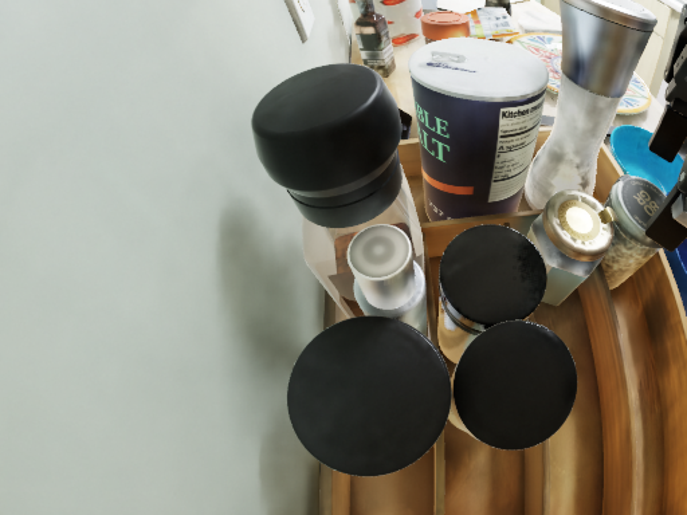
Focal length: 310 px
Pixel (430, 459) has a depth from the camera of 0.172 meters.
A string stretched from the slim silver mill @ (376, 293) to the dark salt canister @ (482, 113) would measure 0.113 meters.
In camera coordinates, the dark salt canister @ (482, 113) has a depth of 0.135 meters.
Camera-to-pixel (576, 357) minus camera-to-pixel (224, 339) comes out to 0.069 meters.
